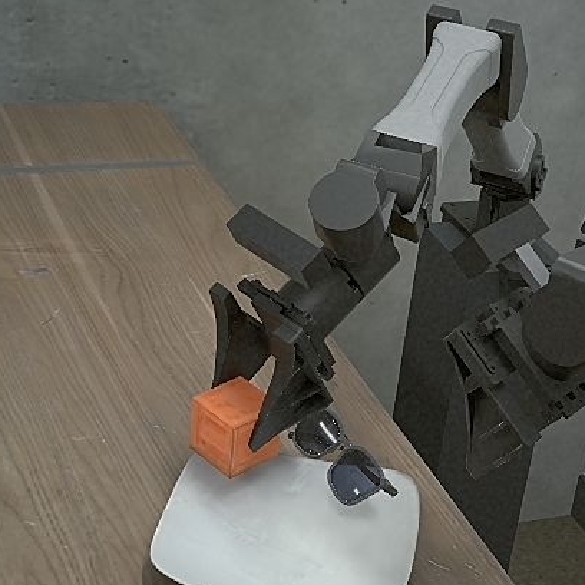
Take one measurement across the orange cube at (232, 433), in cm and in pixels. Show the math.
Real span ≈ 7.6 cm
Edges: (212, 388), (249, 469)
Span in pixels = √((249 - 212)² + (469 - 388)²) = 89 px
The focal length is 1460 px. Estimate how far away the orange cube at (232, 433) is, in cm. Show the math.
Depth = focal length · real span / span in pixels = 1460 · 7.6 / 89 = 124.7 cm
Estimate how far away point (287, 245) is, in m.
1.153
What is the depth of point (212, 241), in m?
1.700
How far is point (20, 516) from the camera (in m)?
1.201
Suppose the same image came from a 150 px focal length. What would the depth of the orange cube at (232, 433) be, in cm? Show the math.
Depth = focal length · real span / span in pixels = 150 · 7.6 / 89 = 12.8 cm
